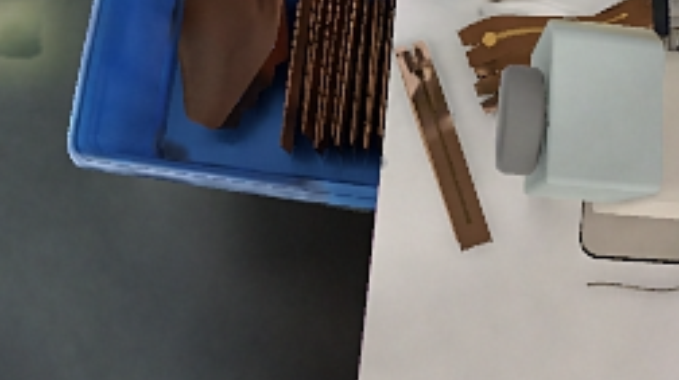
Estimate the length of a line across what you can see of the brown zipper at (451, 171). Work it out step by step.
Actual size ≈ 18.8 cm
Edge pixels: (415, 59), (476, 245)
Size in pixels = √((476 − 415)² + (245 − 59)²) = 196 px
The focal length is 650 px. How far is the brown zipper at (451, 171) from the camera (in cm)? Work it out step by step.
Depth = focal length × actual size ÷ size in pixels = 650 × 18.8 ÷ 196 = 62.3 cm
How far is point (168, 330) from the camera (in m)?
1.44
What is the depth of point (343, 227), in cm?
140.0
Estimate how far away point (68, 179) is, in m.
1.53
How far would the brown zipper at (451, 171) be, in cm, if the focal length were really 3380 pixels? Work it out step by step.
Depth = focal length × actual size ÷ size in pixels = 3380 × 18.8 ÷ 196 = 324.2 cm
